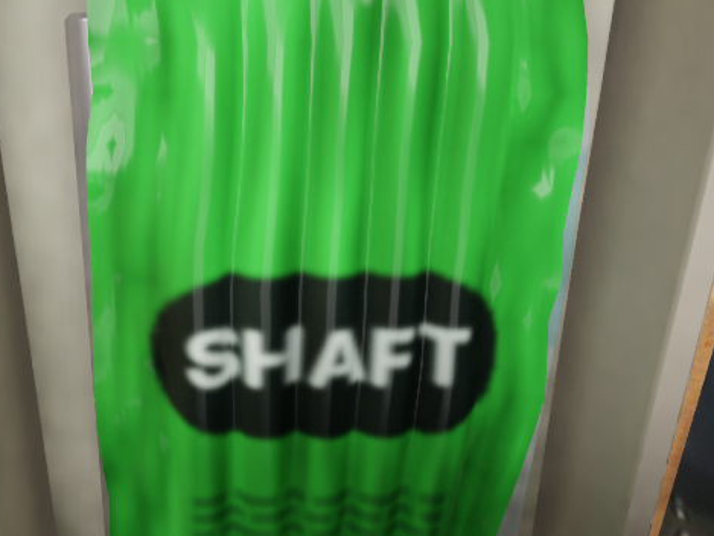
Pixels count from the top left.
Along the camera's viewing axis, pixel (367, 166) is 9.1 centimeters out.
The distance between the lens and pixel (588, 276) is 13.2 centimeters.
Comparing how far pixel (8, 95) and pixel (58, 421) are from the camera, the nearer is pixel (8, 95).
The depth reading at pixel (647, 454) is 12.0 centimeters.
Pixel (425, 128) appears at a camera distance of 8.9 centimeters.
